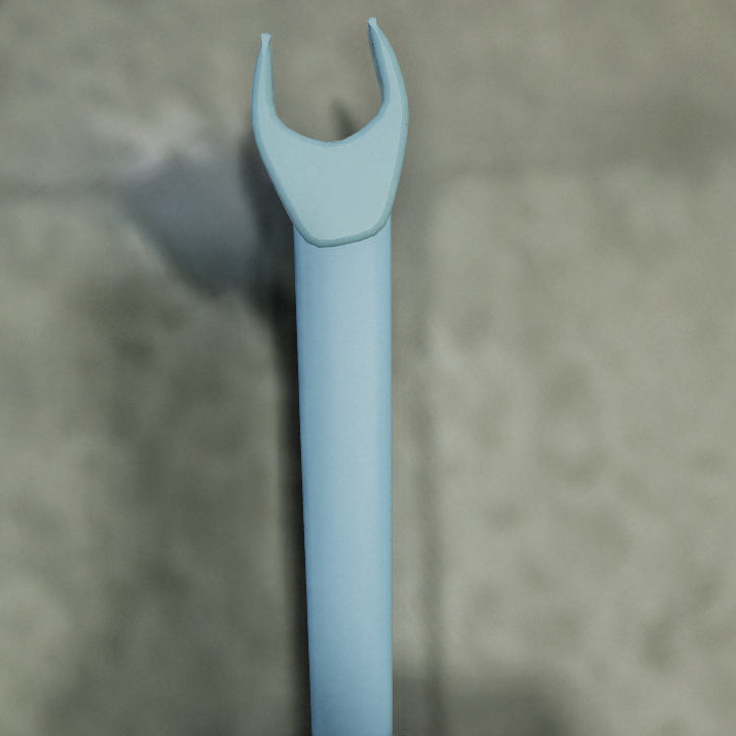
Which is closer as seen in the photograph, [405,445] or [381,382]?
[381,382]

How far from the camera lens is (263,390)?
0.414 feet

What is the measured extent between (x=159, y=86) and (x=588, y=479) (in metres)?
0.08

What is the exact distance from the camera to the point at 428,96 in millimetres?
127

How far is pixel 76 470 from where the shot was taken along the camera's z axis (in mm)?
126

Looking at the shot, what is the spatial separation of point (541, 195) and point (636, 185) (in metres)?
0.01

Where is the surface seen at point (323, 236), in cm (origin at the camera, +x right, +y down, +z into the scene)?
(-0.5, -1.4, 9.6)

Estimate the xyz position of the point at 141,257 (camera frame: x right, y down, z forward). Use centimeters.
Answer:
(-3.1, -1.5, 12.6)

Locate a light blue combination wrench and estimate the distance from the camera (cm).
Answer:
[353,351], 9.7 cm

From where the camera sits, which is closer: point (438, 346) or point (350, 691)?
point (350, 691)

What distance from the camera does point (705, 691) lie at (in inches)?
5.00

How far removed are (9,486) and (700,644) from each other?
0.10 metres

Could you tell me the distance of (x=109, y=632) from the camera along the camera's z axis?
126 millimetres

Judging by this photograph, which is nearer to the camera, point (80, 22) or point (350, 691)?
point (350, 691)

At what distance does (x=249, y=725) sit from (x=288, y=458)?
0.04 metres

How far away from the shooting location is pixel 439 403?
12.7cm

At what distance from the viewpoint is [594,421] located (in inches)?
5.01

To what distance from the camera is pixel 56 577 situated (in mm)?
126
